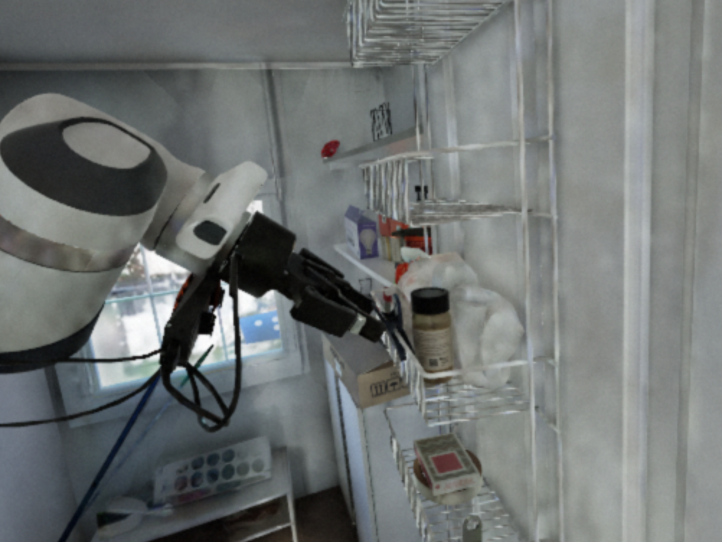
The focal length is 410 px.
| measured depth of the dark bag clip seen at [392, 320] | 47.6 centimeters |
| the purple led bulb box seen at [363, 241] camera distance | 147.2 centimeters |
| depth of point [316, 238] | 183.8 centimeters |
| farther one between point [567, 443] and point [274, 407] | Point [274, 407] |
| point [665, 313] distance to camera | 24.9 centimeters |
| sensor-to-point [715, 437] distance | 22.3 centimeters |
